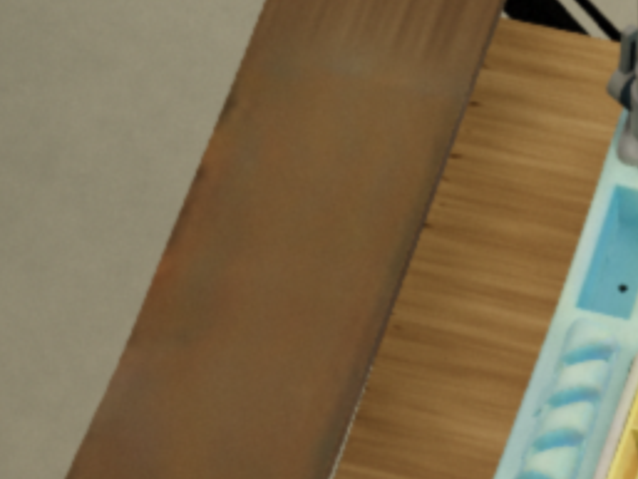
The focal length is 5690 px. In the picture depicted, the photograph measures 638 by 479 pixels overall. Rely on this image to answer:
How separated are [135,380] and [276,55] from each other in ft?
0.81

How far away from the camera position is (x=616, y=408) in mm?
3246

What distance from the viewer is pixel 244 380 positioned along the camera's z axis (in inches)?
128.42

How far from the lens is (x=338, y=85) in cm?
338.6

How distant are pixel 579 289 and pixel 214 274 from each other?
0.21m

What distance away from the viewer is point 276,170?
335.1cm

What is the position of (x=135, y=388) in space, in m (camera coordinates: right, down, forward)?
(-0.105, 0.085, 3.262)

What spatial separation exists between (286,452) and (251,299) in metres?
0.11

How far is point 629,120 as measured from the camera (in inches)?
132.46

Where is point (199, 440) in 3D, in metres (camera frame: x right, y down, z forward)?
(-0.068, 0.115, 3.239)

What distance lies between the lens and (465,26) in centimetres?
340.8

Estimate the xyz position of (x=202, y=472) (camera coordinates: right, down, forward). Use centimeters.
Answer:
(-6.6, 13.2, 322.6)

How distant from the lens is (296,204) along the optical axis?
3335mm

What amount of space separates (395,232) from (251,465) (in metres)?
0.18

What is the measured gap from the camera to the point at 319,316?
3.29 meters

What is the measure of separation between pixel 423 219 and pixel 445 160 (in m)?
0.05

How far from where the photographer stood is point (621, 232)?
11.068 ft
